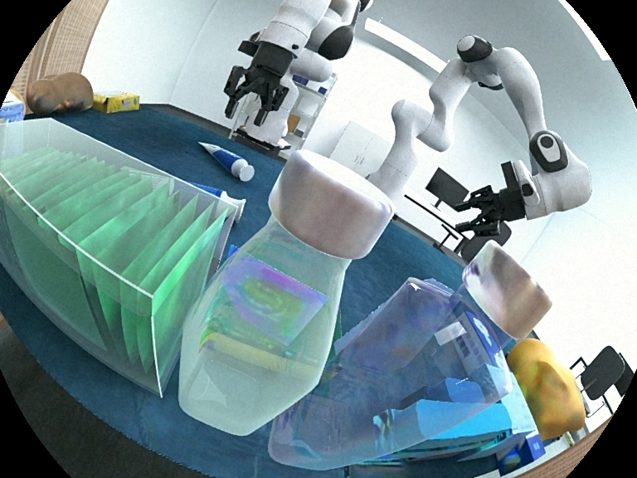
| the clear bottle located at (398, 393) compared to the yellow package located at (102, 99), nearer | clear bottle |
| depth at the toothpaste tube located at (235, 167) (m) | 0.415 |
| distance camera to point (449, 276) (m) | 0.592 |
| camera depth of point (511, 361) (m) | 0.262 |
